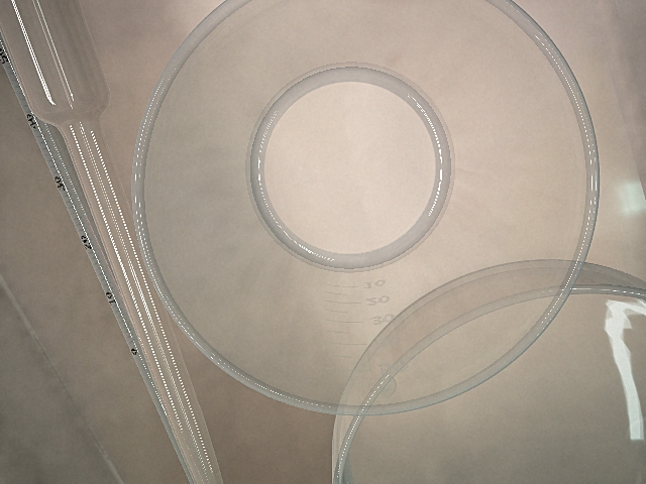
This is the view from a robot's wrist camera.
Operator: what is distance of the clear round container at pixel column 270, row 138 to the camera
I need it in millimeters. Reply in plain English.
Robot: Along the camera's viewing axis, the clear round container at pixel column 270, row 138 is 100mm out.
Operator: Tell me the distance between the camera and the clear plastic dropper pipette at pixel column 72, row 75. I need it in millimeters. Reply in plain English.
Robot: From where the picture was taken, the clear plastic dropper pipette at pixel column 72, row 75 is about 87mm away.
Operator: From this vantage point, how far off is the spot at pixel column 36, row 157 (millimeters)? Reply in plain English.
Robot: The camera is separated from the spot at pixel column 36, row 157 by 103mm.
